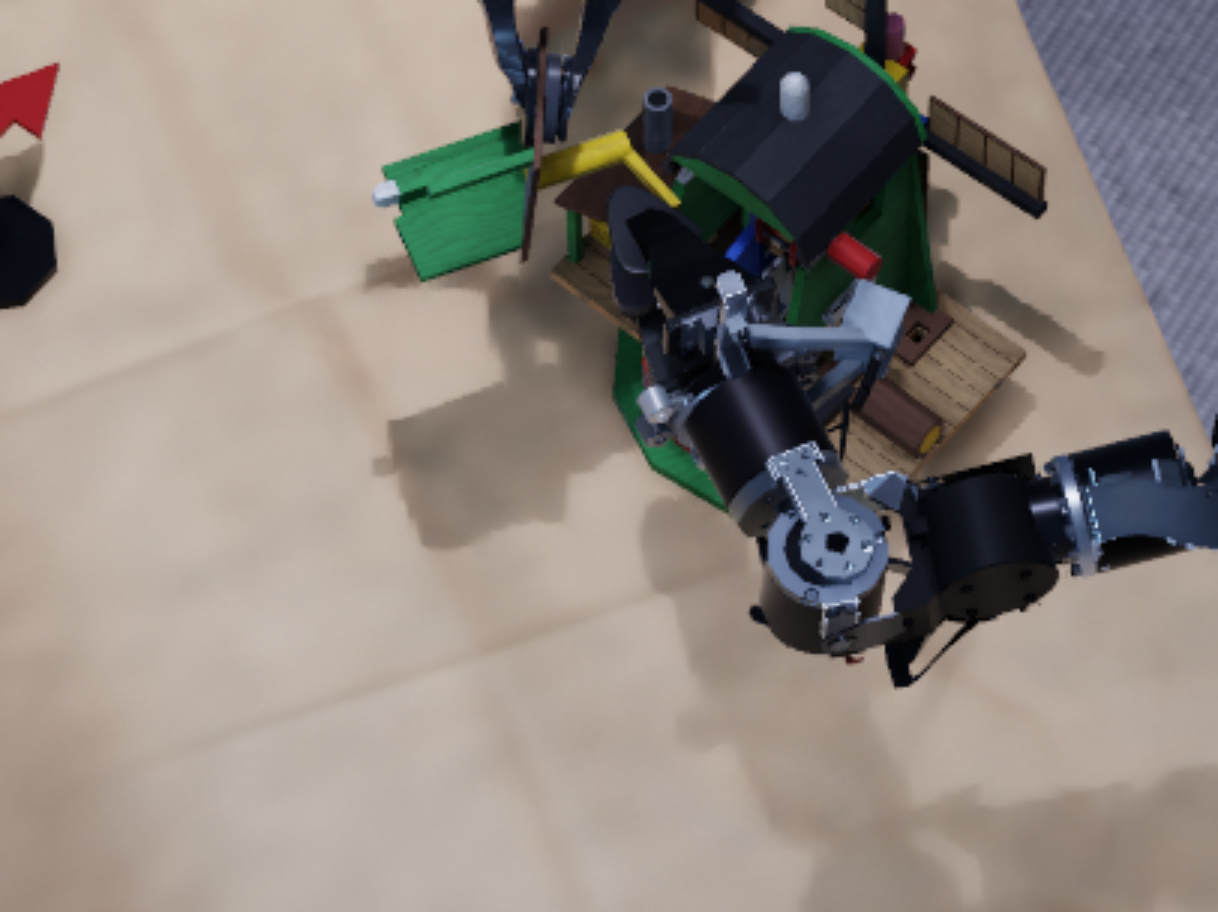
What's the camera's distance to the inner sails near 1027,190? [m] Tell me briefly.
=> 3.26 m from the camera.
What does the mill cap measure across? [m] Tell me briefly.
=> Probably around 0.10 m.
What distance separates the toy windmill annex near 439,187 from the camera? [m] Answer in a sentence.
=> I'd estimate 3.06 m.
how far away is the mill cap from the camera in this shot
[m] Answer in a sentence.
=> I'd say 3.21 m.
